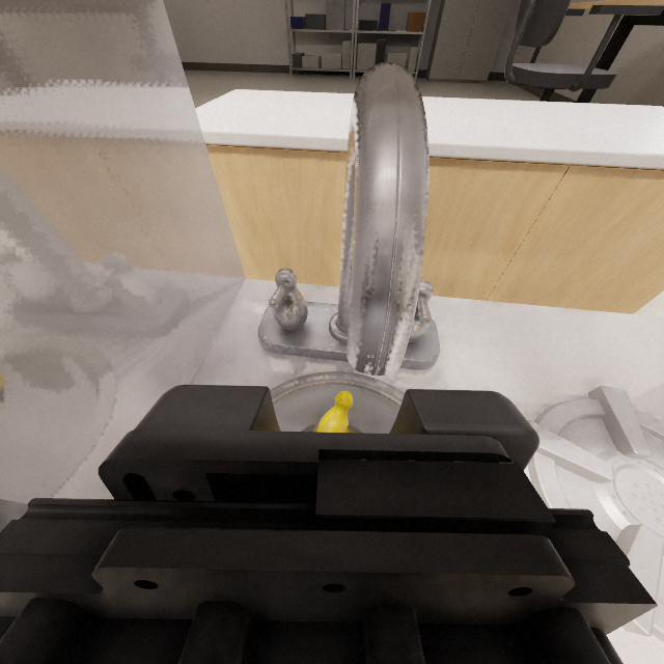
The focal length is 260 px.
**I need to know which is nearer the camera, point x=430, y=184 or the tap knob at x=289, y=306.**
the tap knob at x=289, y=306

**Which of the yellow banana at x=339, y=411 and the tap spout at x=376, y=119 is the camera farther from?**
the yellow banana

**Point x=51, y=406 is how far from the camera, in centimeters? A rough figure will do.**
11 cm

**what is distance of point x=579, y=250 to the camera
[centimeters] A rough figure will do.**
68 cm

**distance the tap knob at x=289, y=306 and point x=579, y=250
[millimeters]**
844 mm

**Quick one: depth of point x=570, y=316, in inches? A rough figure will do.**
10 in

